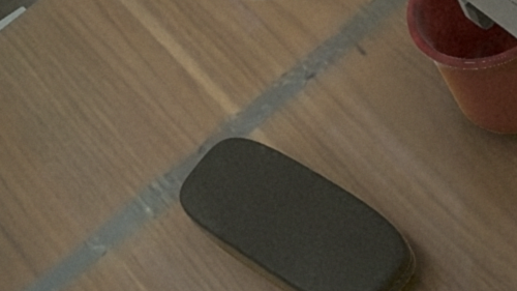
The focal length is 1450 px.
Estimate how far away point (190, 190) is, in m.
0.842
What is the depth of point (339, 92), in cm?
88.8
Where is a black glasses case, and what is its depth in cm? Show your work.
Pixel: (361, 252)
Edge pixels: (264, 278), (330, 180)
Size in the image = sqrt((330 - 264)^2 + (278 - 180)^2) = 118 px
True size: about 6.4 cm
Depth = focal length * true size / size in the image = 1450 * 6.4 / 118 = 78.6 cm
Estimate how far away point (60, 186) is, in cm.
90.9
